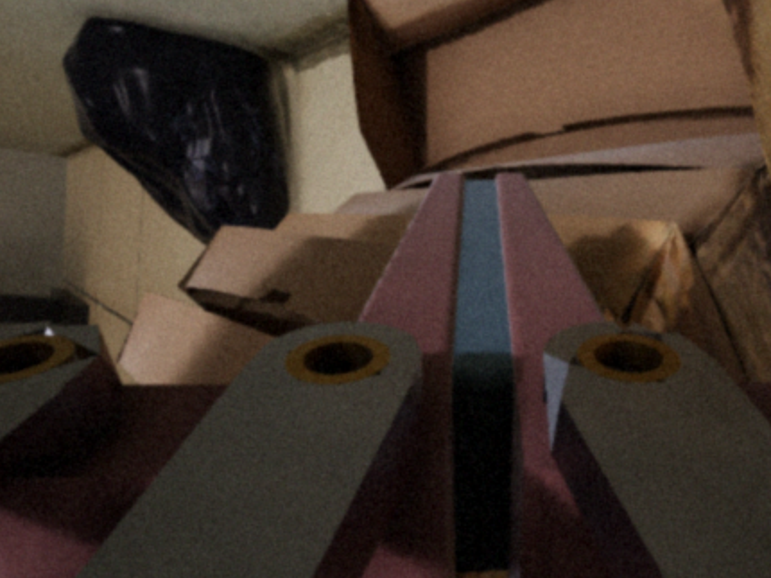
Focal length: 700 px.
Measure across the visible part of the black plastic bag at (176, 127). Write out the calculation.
Real size: about 15.8 cm
Edges: (132, 175), (249, 50)
Size in the image = sqrt((249 - 132)^2 + (175 - 50)^2) = 171 px
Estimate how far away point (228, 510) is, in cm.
2.8
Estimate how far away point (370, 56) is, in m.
0.248
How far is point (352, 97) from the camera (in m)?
0.536
